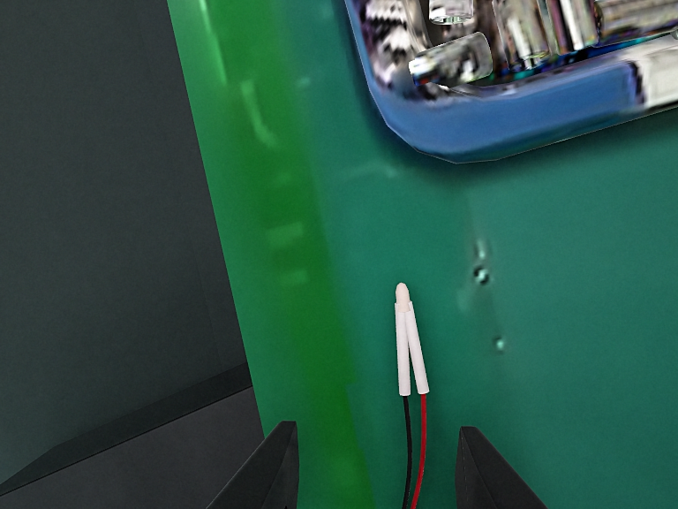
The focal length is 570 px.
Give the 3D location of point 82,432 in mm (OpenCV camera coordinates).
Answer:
(-424, 294, 938)

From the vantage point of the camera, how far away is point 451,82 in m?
0.117

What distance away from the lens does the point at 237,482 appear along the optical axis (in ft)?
0.269

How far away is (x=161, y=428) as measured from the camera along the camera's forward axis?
2.229 ft

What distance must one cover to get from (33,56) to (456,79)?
0.983 meters

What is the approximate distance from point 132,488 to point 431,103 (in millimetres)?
703

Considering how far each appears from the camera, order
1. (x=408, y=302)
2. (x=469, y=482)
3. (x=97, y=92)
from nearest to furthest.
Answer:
1. (x=469, y=482)
2. (x=408, y=302)
3. (x=97, y=92)

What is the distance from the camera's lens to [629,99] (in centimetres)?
11.4

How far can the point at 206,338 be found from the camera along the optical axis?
0.916 metres

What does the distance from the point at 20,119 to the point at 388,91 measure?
971 millimetres

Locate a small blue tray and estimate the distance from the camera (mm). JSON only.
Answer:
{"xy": [464, 132], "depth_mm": 116}

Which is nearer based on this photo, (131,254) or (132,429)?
(132,429)

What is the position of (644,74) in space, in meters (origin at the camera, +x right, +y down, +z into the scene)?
(0.061, -0.036, 0.113)

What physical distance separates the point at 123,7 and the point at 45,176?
11.63 inches

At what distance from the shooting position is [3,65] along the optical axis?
91.0cm

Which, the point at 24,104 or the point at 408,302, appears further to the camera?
the point at 24,104

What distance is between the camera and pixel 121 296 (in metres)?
0.921

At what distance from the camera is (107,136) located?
90.7cm
